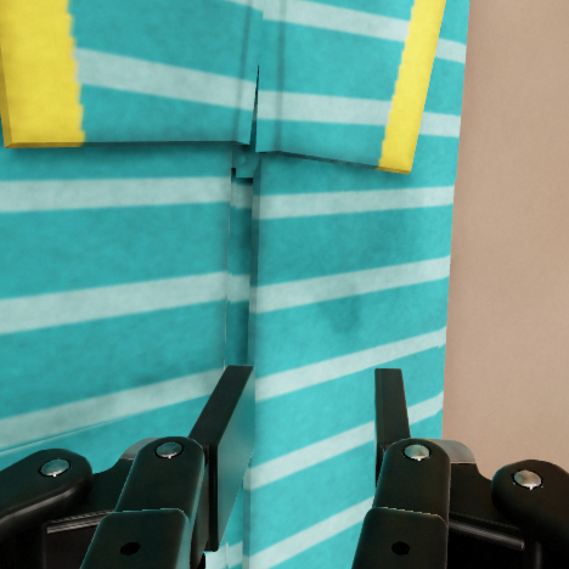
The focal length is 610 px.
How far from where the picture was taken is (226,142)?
156 millimetres

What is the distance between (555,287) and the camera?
27.6 centimetres

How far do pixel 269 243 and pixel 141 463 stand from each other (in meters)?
0.07

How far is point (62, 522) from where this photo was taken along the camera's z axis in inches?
4.49

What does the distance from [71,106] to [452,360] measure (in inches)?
6.82

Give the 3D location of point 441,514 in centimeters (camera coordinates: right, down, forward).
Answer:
(2.4, 3.4, 9.9)

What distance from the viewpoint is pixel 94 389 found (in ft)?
0.52

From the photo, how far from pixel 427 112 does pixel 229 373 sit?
106mm

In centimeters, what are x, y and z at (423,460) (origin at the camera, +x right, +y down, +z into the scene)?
(2.5, 2.9, 11.2)

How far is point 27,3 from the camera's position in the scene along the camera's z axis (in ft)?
0.40

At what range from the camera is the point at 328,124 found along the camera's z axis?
0.560 feet

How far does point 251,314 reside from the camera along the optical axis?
179 mm

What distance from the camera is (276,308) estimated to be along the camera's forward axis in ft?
0.59

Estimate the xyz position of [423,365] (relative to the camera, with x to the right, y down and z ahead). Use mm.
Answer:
(50, 27, 223)

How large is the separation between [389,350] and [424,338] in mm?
17

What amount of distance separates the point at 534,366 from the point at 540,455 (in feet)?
0.15

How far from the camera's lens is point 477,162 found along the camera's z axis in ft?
0.75
